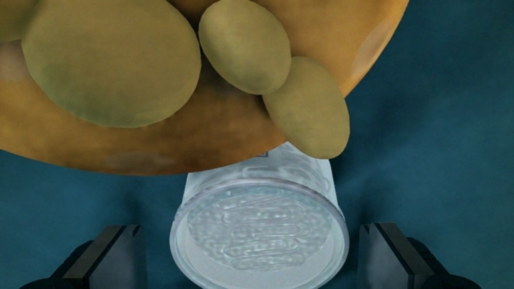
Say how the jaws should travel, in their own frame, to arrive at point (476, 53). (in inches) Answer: right 2.9; up 2.5; forward 0.4
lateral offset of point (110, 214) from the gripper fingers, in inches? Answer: left 2.4
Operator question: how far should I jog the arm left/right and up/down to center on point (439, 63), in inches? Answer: right 2.5; up 2.4
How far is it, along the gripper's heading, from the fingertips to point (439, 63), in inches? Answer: 0.5
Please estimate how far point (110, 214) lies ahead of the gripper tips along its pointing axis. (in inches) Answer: 1.7
